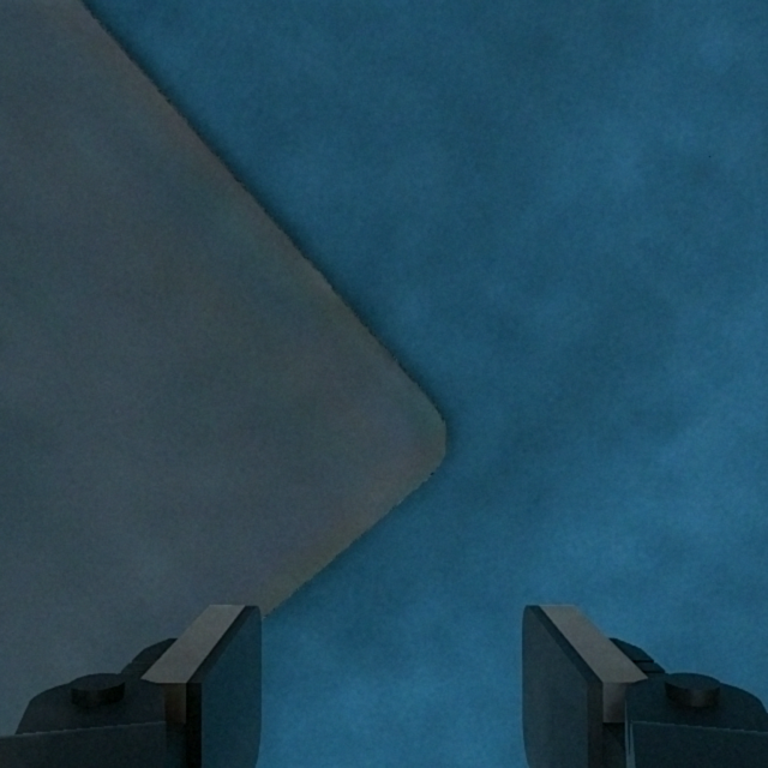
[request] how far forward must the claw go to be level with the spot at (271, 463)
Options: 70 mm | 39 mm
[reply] 70 mm
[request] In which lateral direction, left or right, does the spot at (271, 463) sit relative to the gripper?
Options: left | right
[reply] left
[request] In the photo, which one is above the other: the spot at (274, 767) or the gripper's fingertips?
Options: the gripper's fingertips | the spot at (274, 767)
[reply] the gripper's fingertips
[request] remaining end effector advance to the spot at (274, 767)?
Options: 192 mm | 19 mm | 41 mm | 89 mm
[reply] 89 mm
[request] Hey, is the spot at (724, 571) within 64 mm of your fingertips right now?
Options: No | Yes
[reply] No
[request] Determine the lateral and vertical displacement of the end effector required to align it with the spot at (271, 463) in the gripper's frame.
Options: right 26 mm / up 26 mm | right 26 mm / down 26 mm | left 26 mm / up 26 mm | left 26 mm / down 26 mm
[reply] left 26 mm / up 26 mm
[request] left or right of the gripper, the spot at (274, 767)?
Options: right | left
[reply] left
